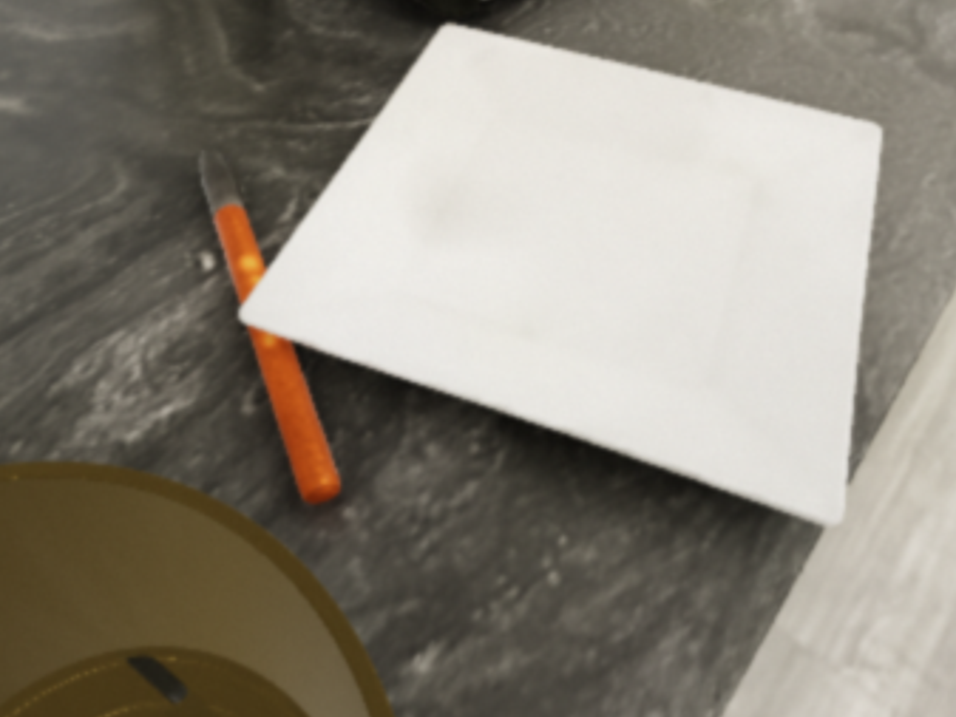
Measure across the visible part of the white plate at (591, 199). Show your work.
Real span ~ 18.1 cm
Edges: (352, 151), (859, 328)
Apparent span = sqrt((859 - 352)**2 + (328 - 151)**2) = 537 px
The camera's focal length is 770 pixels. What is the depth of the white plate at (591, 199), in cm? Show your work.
Distance = focal length * real span / apparent span = 770 * 18.1 / 537 = 26.0 cm
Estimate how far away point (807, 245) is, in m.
0.266
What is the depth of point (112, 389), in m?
0.247
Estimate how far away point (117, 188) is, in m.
0.305
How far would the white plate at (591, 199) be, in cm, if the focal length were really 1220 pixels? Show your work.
Distance = focal length * real span / apparent span = 1220 * 18.1 / 537 = 41.1 cm
